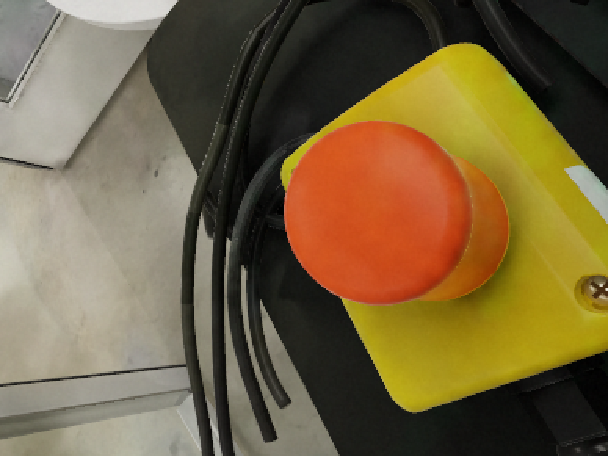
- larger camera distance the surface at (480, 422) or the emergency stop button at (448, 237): surface at (480, 422)
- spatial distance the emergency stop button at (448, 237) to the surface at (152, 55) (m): 0.239
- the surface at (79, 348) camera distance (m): 1.630
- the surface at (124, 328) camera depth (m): 1.531
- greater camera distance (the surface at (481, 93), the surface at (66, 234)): surface at (66, 234)
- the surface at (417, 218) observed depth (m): 0.107
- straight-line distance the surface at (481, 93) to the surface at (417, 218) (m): 0.056
